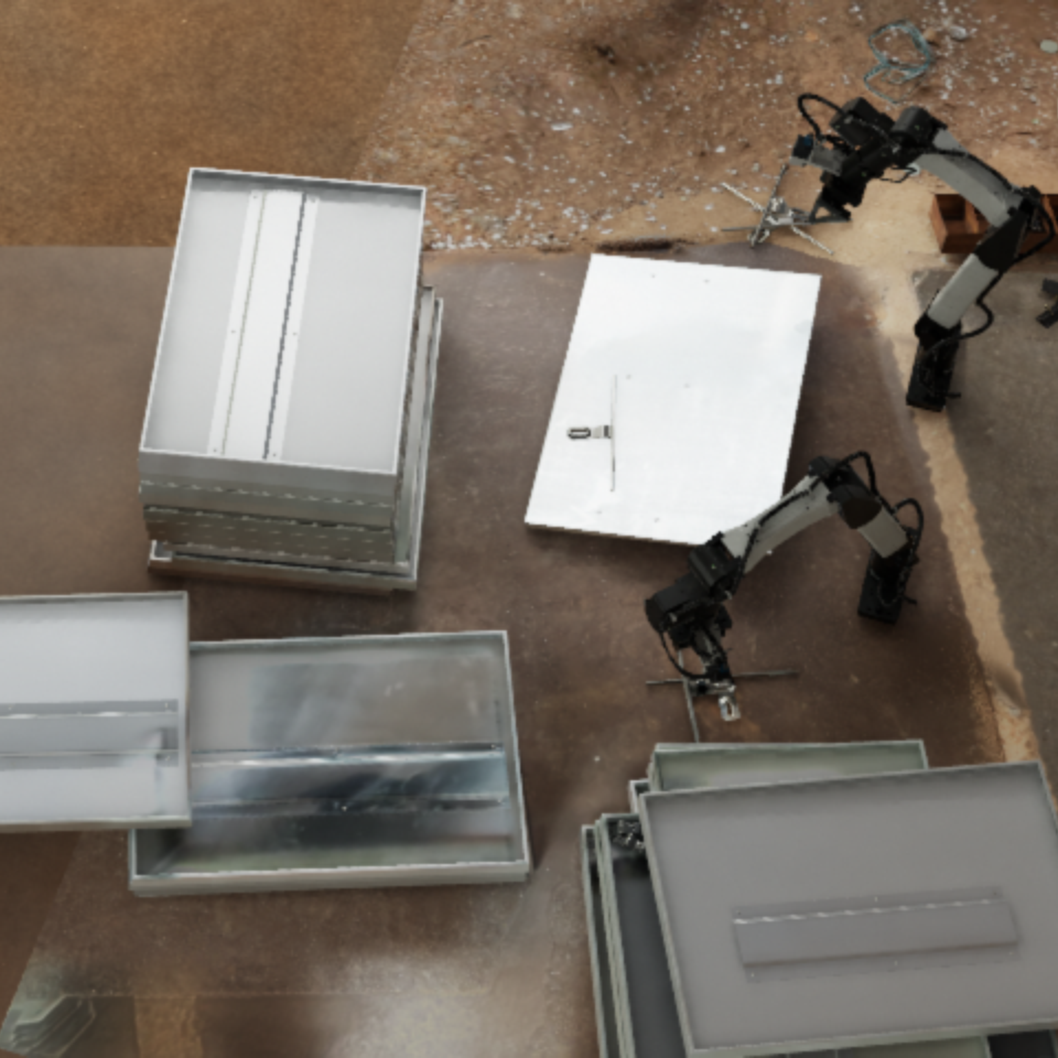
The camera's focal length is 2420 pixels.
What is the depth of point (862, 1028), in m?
3.492
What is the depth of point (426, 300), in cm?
443.4
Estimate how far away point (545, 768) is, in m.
3.978
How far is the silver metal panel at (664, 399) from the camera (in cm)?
429.6
